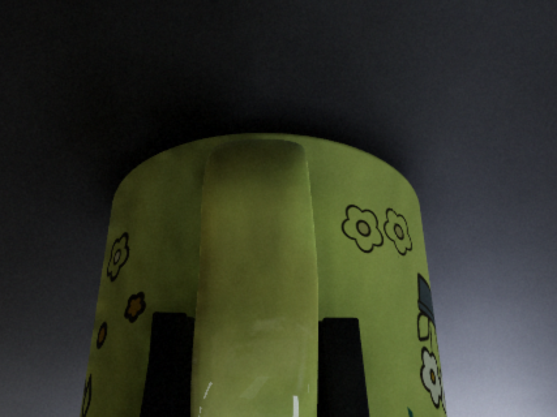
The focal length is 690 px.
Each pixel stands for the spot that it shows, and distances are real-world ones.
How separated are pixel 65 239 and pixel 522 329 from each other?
17.3 cm

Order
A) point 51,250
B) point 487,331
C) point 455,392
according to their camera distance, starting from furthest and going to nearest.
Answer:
1. point 455,392
2. point 487,331
3. point 51,250

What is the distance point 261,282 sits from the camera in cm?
9.6

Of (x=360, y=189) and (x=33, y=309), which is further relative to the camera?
(x=33, y=309)

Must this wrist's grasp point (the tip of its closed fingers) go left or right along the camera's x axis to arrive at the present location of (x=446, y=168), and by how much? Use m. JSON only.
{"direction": "right", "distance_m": 0.048}

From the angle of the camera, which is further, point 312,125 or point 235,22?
point 312,125

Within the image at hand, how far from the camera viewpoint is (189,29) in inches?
5.52

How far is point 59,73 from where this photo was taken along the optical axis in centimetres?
14.9

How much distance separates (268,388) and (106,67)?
0.087 metres

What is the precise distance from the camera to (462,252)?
0.712ft

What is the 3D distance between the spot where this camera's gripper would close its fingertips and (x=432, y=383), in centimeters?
4.8

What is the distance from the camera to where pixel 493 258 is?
0.221 metres

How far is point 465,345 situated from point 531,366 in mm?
42

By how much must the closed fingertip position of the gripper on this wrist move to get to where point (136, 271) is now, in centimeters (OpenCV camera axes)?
(-2.7, -1.1, 3.2)

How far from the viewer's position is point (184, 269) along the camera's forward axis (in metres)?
0.140

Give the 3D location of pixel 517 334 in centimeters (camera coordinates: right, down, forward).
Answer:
(9.3, 4.9, 27.0)

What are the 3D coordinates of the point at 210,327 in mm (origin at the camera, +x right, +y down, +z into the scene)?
(-9, 16, 93)

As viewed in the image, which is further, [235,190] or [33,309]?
[33,309]

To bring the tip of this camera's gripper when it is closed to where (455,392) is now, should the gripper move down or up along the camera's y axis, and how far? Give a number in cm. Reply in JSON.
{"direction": "down", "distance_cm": 6.2}

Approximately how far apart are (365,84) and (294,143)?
4.1 cm

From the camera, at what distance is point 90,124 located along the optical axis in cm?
16.3

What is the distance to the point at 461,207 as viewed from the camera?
19.7 cm

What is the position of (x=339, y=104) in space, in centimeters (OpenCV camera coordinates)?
(1.4, -2.4, 16.0)

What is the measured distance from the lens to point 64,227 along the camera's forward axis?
0.650 ft

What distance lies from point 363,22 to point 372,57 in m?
0.010

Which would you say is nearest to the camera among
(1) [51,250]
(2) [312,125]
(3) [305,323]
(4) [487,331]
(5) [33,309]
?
(3) [305,323]
